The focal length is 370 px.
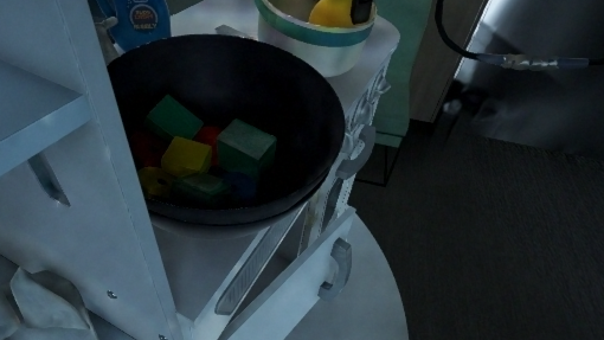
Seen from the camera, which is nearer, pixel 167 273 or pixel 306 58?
pixel 167 273

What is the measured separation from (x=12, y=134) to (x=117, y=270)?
0.13 meters

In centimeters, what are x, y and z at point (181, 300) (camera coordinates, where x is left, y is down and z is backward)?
(7.8, 8.4, -22.6)

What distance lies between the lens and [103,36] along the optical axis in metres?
0.35

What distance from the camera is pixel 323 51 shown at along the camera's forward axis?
0.38 meters

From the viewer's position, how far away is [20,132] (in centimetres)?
9.5

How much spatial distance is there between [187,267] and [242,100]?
0.500ft

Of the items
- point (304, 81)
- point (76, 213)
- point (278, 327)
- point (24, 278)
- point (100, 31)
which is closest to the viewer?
point (76, 213)

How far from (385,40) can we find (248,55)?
1.008 ft

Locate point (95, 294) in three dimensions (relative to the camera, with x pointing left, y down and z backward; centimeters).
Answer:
(15.1, 9.1, -25.2)

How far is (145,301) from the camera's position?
209 millimetres

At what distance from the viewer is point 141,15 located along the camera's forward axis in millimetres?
415

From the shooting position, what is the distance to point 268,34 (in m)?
0.39

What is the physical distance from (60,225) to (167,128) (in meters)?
0.11

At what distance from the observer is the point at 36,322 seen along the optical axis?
0.23 m

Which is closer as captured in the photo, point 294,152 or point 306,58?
point 294,152

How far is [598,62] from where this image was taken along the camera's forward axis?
293mm

